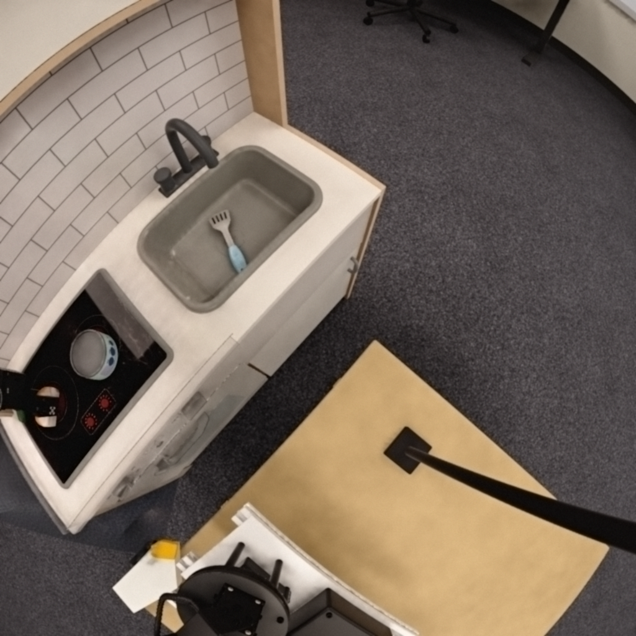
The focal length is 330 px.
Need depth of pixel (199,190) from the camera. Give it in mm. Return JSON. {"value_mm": 459}
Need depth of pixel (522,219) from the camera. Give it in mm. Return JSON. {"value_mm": 1067}
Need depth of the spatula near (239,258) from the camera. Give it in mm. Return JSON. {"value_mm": 475}
